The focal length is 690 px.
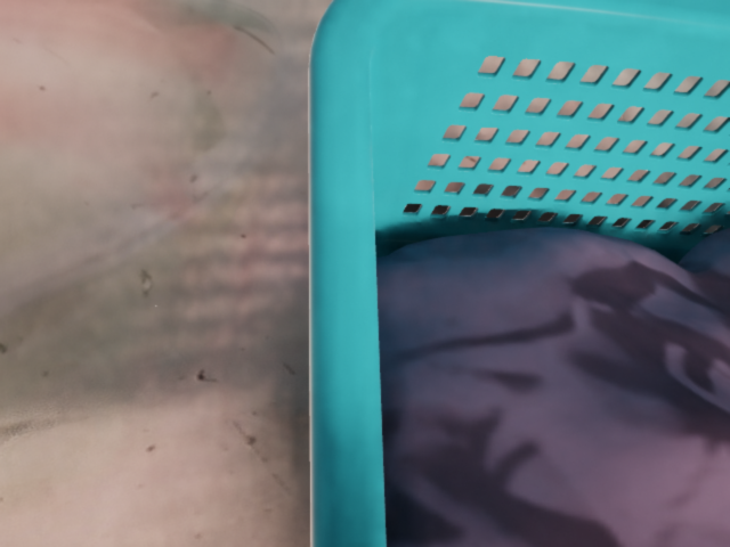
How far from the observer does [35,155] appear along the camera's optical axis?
23.1 centimetres

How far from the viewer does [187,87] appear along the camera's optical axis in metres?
0.253

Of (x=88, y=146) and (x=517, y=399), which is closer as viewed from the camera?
(x=517, y=399)

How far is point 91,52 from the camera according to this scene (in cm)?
24.6

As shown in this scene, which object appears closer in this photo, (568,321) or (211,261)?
(568,321)

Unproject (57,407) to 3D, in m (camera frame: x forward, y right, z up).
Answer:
(0.211, -0.094, -0.041)

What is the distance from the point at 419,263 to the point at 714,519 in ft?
0.360

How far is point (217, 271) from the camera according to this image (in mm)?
236

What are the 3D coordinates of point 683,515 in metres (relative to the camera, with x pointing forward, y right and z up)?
(0.142, 0.065, -0.050)

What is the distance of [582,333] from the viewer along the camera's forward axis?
0.181m

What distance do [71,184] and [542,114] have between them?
0.154 m

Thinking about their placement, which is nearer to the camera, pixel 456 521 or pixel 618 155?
pixel 456 521

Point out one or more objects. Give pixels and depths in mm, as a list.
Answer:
- turquoise plastic basket (407, 56): 174 mm

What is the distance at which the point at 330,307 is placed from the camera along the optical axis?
132mm

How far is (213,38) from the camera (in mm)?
261

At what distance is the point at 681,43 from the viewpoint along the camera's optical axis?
0.611ft

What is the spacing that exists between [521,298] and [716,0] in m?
0.095

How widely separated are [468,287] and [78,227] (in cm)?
12.9
